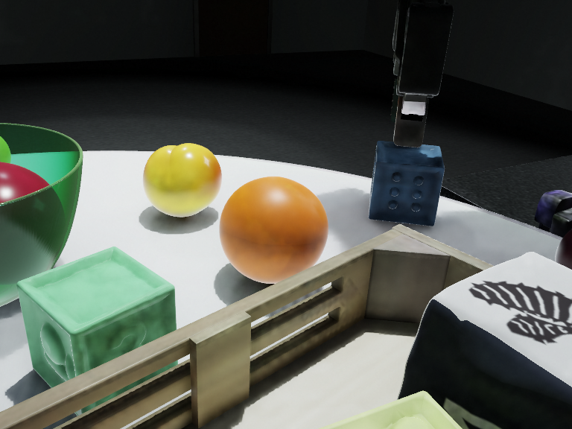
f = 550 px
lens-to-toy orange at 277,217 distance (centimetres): 33
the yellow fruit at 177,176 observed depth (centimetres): 42
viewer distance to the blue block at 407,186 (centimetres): 45
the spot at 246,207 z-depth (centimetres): 34
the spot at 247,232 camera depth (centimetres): 33
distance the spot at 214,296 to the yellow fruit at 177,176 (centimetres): 11
